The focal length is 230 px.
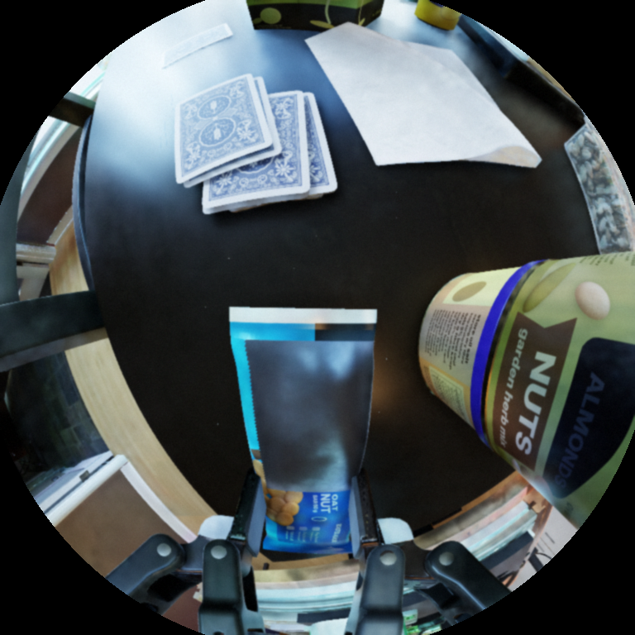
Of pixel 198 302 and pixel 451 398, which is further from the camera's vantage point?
pixel 198 302

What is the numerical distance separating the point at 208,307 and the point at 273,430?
8.2 cm

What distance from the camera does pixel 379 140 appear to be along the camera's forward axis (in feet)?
0.367

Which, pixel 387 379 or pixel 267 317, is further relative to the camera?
pixel 387 379

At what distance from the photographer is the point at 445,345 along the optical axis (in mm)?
91

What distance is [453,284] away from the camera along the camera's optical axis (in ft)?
0.361

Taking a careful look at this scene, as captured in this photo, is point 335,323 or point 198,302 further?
point 198,302

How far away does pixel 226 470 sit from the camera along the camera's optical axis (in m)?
0.133

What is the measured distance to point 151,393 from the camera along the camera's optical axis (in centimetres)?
13.0

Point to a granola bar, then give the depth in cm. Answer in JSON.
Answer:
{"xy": [318, 407], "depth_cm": 7.4}

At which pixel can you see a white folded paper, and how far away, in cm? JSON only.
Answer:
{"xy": [390, 111], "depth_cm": 10.9}

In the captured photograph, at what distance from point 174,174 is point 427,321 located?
18.7cm

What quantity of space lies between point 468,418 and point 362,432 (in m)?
0.047

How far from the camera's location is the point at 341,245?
0.120 metres

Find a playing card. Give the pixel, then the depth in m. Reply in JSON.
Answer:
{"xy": [209, 121], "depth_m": 0.102}

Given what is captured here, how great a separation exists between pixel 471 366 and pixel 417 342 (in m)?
0.051

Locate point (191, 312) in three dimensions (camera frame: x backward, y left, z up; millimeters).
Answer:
(-124, 75, 3)

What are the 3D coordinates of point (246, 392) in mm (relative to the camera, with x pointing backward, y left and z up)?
(-75, 25, -26)

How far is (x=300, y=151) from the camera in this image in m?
0.108

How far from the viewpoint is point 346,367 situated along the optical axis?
0.075 m
